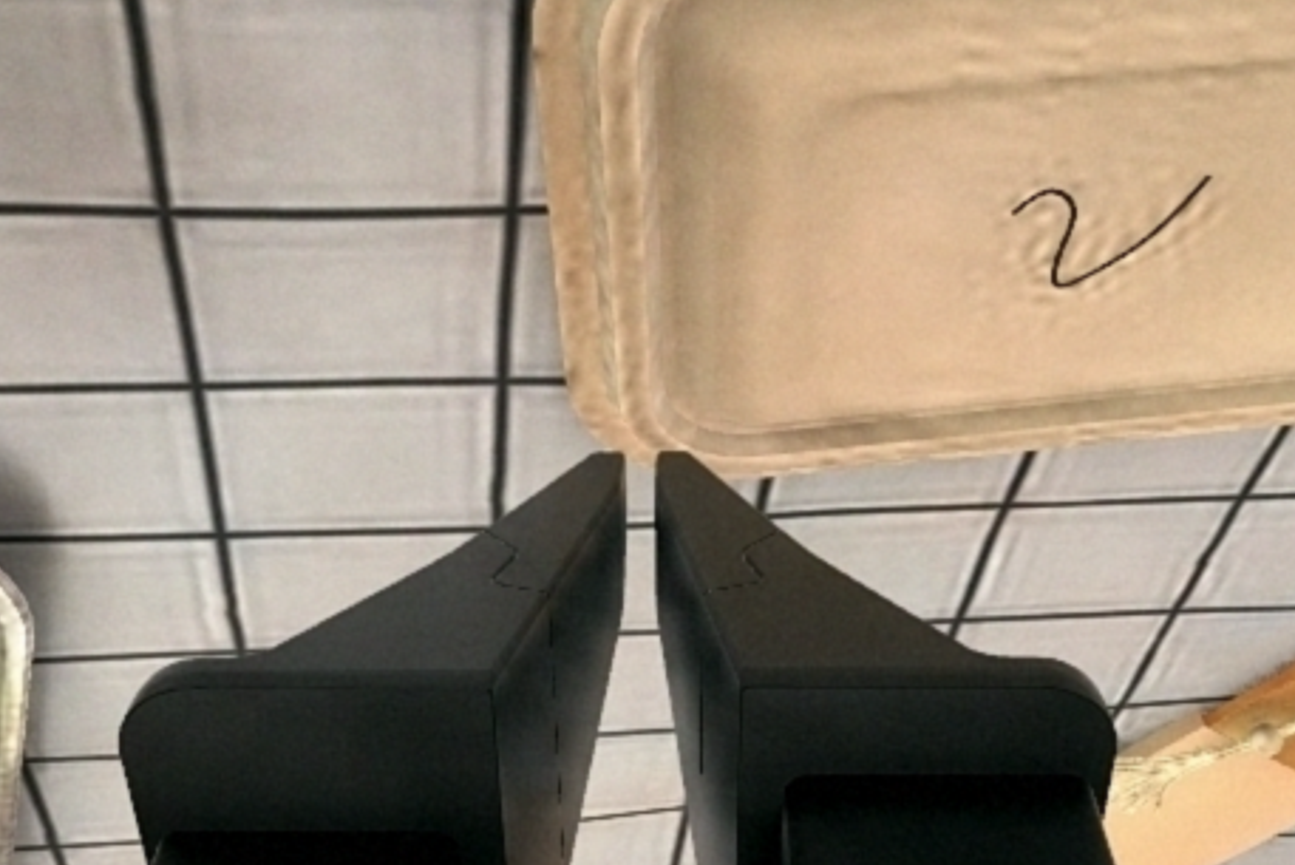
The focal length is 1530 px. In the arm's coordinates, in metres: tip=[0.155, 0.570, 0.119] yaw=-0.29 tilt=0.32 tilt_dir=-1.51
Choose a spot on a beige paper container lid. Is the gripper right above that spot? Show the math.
Beige paper container lid: at (1086, 182)
Where the gripper would land: (612, 242)
Gap right in the image ≈ 0.067 m
Gap up in the image ≈ 0.006 m
Image right, in the arm's axes = (cos(yaw), sin(yaw)) = (cos(-0.29), sin(-0.29)) = (0.958, -0.286)
Image up, in the arm's axes = (-sin(yaw), cos(yaw)) = (0.286, 0.958)
Move = gap right × image right + gap up × image up = 0.067 × (0.958, -0.286) + 0.006 × (0.286, 0.958) = (0.066, -0.013) m
Goal = tip + move = (0.155, 0.570) + (0.066, -0.013) = (0.221, 0.557) m
Length of the move = √(0.066² + (-0.013)²) = 0.067 m
Lined up (within 0.02 m)? 0.067 ≥ 0.02, so no
